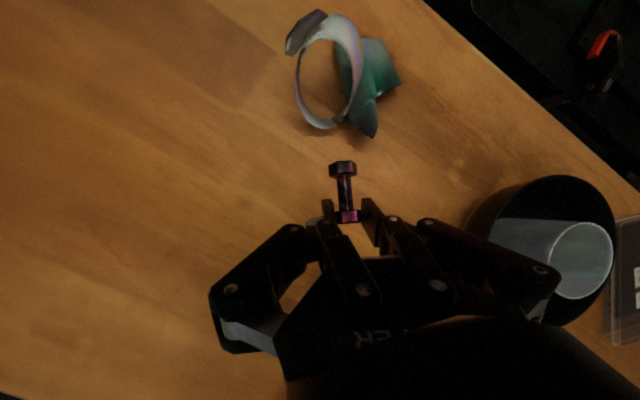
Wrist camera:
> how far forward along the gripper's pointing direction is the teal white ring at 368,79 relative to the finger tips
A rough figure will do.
10 centimeters
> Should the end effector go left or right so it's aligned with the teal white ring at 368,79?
right
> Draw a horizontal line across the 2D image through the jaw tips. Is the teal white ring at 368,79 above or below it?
above
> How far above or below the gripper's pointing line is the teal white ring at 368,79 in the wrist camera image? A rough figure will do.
10 centimeters up
